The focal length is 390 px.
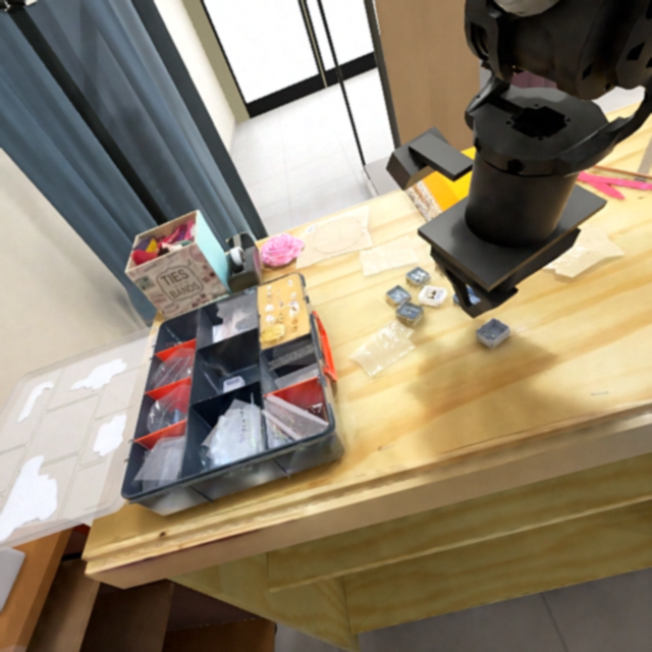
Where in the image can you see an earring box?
[495,337]

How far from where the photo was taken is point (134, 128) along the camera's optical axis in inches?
47.29

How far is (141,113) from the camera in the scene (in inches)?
46.29

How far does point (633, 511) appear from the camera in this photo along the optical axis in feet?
3.031

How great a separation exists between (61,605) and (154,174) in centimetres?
119.3

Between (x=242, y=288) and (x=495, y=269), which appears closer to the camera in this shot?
(x=495, y=269)

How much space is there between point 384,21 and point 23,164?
3.636 ft

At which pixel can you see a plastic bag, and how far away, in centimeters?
(392, 342), 39.0 centimeters

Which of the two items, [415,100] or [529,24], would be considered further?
[415,100]

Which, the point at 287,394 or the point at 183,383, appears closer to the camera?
the point at 287,394

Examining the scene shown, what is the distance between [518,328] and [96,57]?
52.04 inches

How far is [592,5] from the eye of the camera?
13.0 cm

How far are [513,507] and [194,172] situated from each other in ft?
3.461

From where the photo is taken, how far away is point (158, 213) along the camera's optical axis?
52.38 inches

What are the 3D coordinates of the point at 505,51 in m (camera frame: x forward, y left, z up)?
(0.169, -0.079, 0.120)

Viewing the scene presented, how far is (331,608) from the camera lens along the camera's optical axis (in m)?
0.864

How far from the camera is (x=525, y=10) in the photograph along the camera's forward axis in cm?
13.9

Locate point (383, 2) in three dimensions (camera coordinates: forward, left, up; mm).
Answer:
(1148, -171, 961)

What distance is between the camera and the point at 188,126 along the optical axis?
1.042 m
